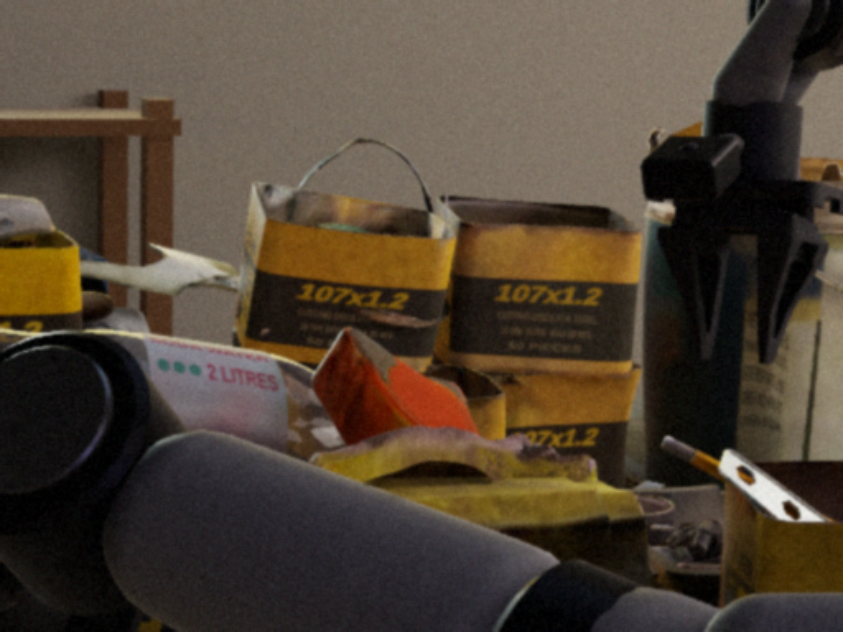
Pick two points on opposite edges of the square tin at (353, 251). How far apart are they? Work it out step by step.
Actual span: about 14.4 cm
Edge pixels: (244, 243), (452, 259)
Span in pixels = sqrt((452 - 244)^2 + (259 - 243)^2) = 209 px
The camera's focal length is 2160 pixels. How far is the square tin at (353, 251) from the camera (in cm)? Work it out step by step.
Distance from the camera = focal length * actual span / span in pixels = 2160 * 14.4 / 209 = 148.8 cm
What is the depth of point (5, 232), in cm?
127.0
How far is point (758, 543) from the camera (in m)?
1.08
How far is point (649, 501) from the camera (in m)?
1.40
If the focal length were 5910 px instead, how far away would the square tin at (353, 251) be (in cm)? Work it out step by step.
Distance from the camera = focal length * actual span / span in pixels = 5910 * 14.4 / 209 = 407.2 cm
